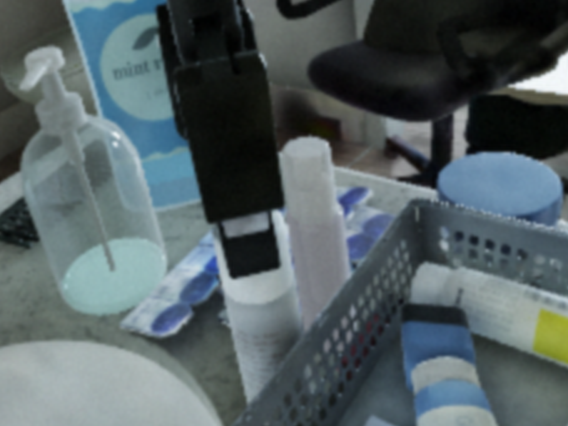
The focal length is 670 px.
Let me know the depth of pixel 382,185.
about 53 cm
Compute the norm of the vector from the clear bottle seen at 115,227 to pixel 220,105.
about 23 cm
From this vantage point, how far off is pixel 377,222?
about 48 cm
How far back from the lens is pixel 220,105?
about 19 cm
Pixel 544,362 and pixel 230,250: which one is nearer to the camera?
pixel 230,250
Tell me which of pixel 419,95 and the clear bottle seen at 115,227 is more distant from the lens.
pixel 419,95
